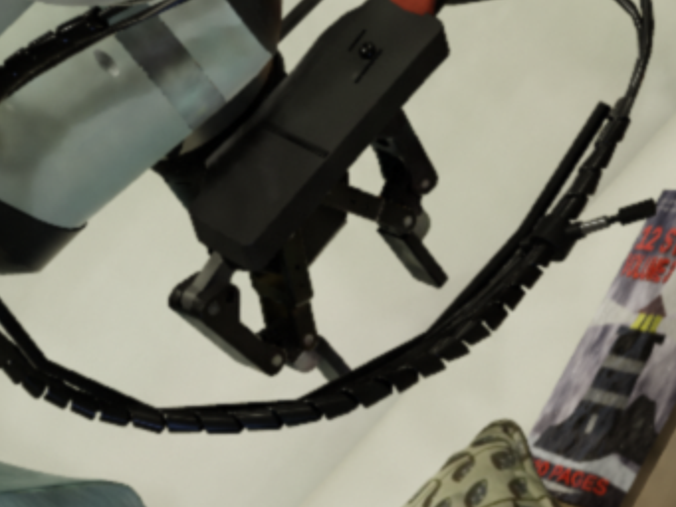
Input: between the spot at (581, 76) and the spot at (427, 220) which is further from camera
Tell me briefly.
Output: Probably the spot at (581, 76).
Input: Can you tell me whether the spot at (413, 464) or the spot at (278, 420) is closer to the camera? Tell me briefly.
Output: The spot at (278, 420) is closer to the camera.
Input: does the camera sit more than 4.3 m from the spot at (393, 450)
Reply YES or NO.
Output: NO
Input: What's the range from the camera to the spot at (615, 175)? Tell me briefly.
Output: About 2.21 m.
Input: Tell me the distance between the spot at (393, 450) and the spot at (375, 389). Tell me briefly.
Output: Around 0.47 m.
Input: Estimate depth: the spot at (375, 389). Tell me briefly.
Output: That's 1.73 m.
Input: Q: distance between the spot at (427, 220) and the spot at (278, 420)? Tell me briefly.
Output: Straight line: 0.24 m.
